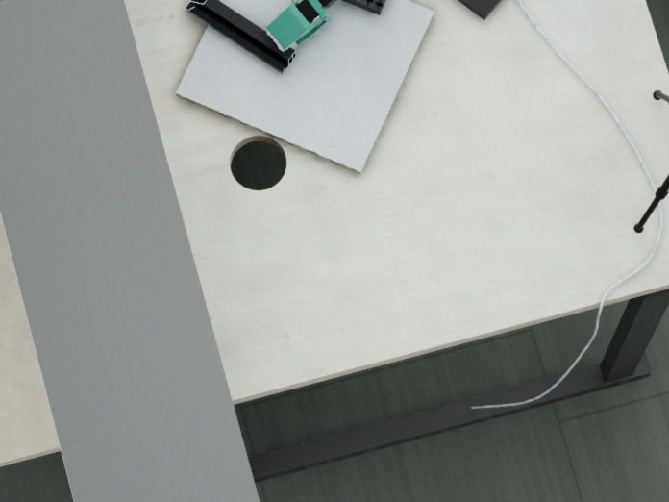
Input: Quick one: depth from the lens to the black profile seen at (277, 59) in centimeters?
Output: 427 centimetres.
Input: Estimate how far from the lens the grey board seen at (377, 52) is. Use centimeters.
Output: 427 centimetres.
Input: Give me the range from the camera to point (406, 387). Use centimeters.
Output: 493 centimetres.
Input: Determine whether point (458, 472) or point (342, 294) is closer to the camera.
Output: Point (342, 294).
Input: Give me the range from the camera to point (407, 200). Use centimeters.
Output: 424 centimetres.
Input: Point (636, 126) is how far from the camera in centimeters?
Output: 427 centimetres.
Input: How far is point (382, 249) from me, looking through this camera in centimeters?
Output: 422 centimetres.
